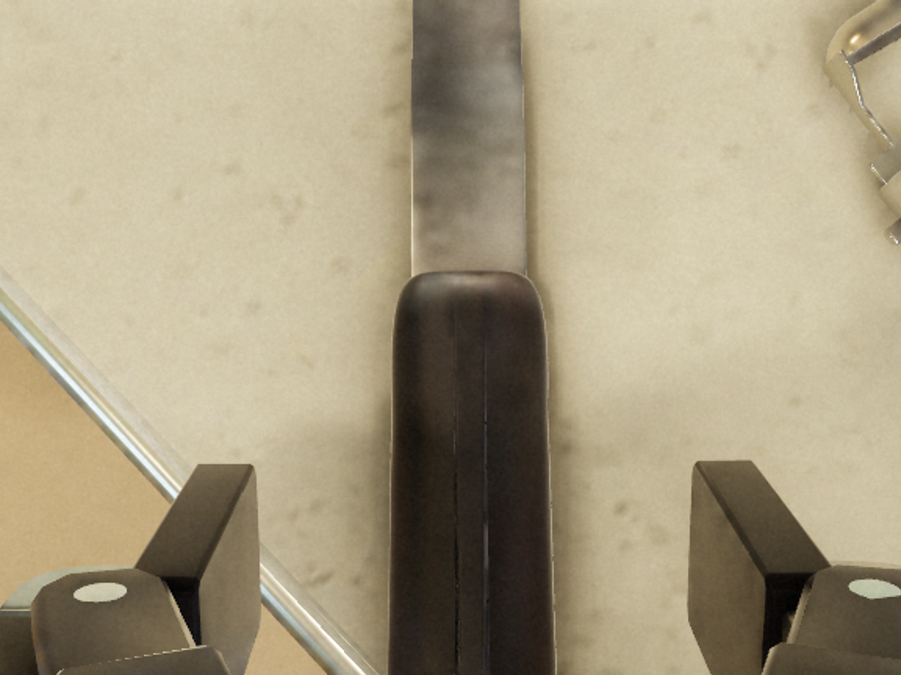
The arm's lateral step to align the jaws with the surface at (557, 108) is 2 cm right.
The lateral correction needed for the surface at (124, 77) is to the left.
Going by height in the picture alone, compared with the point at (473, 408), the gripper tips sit lower.
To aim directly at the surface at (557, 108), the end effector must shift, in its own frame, up.
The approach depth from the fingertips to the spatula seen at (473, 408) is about 6 cm.
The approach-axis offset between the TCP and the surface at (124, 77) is 10 cm.
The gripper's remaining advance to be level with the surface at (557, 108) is 10 cm.
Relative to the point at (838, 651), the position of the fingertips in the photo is higher.
